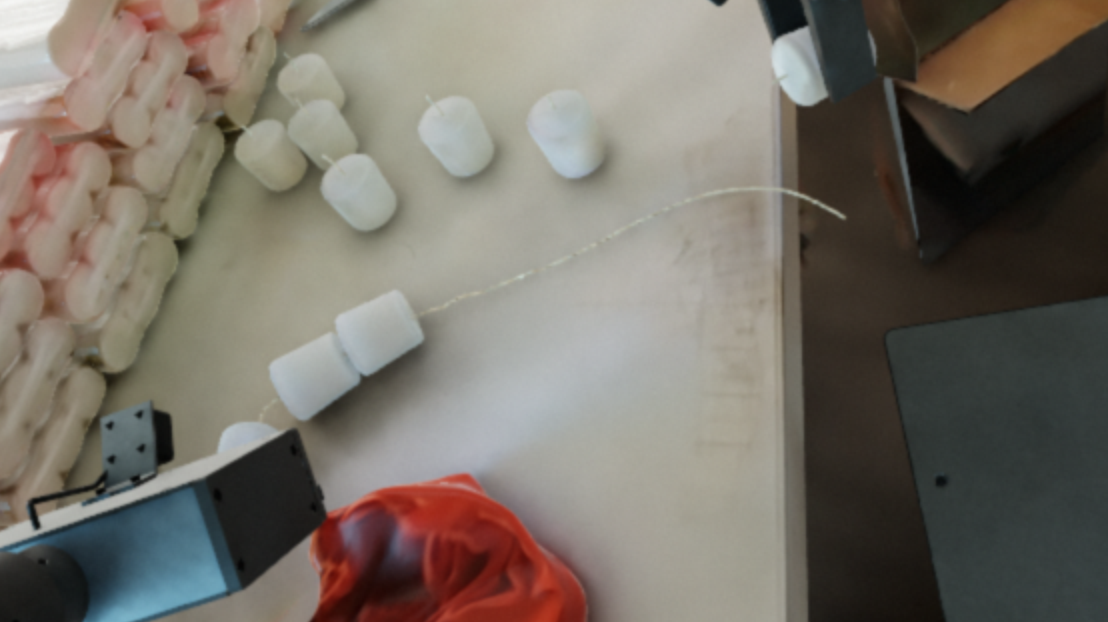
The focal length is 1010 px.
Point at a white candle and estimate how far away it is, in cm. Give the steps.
Pixel: (797, 81)
Edge pixels: (784, 34), (805, 105)
Size in pixels = sqrt((805 - 784)**2 + (105 - 34)**2) = 74 px
Physical size ~ 3.8 cm
Depth = focal length * physical size / size in pixels = 1010 * 3.8 / 74 = 51.9 cm
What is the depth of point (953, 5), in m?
1.387
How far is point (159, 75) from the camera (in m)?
0.711
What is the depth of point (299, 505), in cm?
42.7
